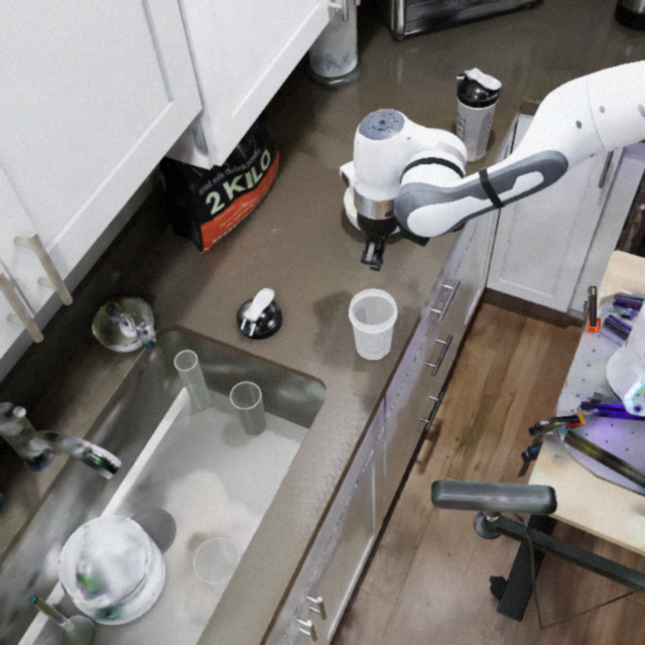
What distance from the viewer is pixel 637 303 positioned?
170.7 centimetres

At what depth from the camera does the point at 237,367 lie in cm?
168.4

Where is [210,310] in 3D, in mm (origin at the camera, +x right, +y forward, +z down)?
(-240, 1671, -25)

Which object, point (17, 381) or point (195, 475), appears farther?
point (195, 475)

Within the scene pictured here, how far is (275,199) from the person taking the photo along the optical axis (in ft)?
6.056

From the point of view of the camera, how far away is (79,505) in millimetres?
1580

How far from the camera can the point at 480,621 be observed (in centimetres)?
216.7

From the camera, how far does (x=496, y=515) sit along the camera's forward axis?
114.9cm

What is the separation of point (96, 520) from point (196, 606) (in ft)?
0.850

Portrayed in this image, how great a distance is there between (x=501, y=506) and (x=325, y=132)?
1163 mm

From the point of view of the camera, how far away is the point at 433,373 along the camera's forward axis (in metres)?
1.951

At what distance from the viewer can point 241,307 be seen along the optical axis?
1.640m

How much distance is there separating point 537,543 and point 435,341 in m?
0.890

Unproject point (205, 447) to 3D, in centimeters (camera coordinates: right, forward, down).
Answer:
(-26.1, 174.2, 27.9)

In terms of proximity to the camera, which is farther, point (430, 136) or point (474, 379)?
point (474, 379)

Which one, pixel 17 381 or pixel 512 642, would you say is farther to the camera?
pixel 512 642

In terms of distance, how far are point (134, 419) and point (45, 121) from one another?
2.979 ft
